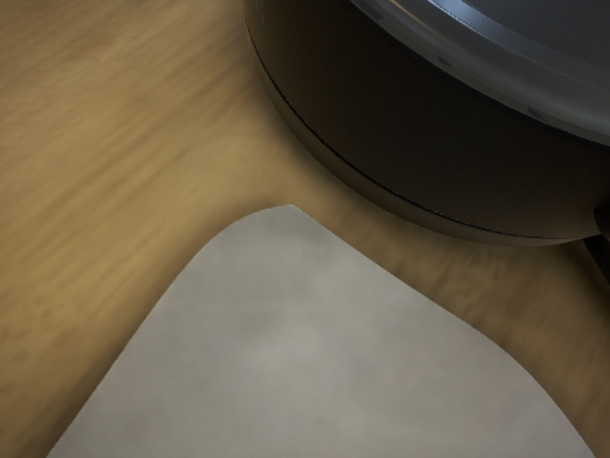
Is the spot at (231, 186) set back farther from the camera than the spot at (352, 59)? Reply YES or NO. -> YES
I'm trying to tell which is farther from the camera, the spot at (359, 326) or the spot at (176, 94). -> The spot at (176, 94)
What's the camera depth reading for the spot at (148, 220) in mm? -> 112 mm
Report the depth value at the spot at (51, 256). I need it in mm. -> 105 mm
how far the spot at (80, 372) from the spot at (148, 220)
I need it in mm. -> 36 mm
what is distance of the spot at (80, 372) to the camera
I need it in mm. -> 97 mm
